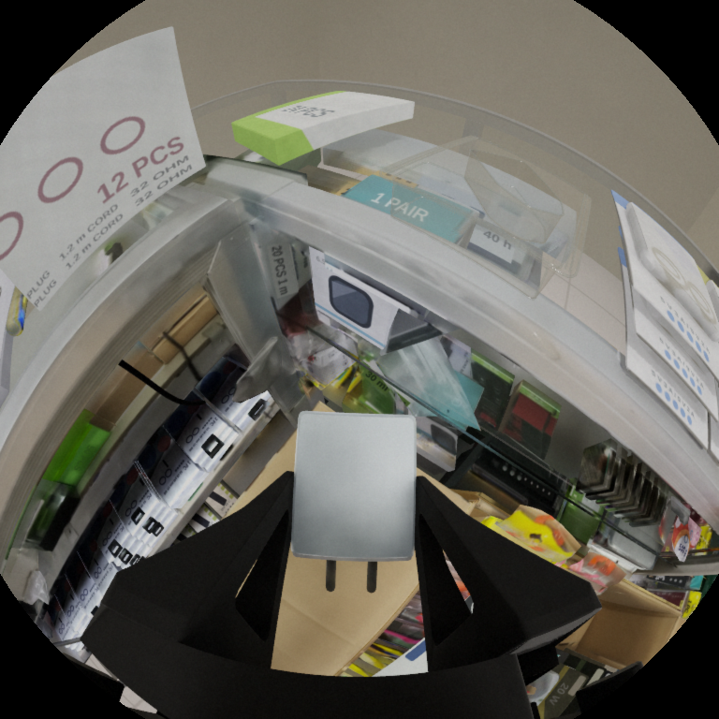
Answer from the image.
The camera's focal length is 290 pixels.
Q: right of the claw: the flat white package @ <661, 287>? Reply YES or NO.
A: YES.
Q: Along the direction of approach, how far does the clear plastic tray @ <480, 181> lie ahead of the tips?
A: 8.4 cm along the approach axis.
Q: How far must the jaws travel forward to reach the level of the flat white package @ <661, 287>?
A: Roughly 3.7 cm.
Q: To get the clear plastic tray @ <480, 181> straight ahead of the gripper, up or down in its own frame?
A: Shift up.
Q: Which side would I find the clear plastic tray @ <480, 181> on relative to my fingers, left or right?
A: Should be right.
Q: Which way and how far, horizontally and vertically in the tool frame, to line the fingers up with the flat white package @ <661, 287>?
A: Move the gripper 19.7 cm right and 8.7 cm up.
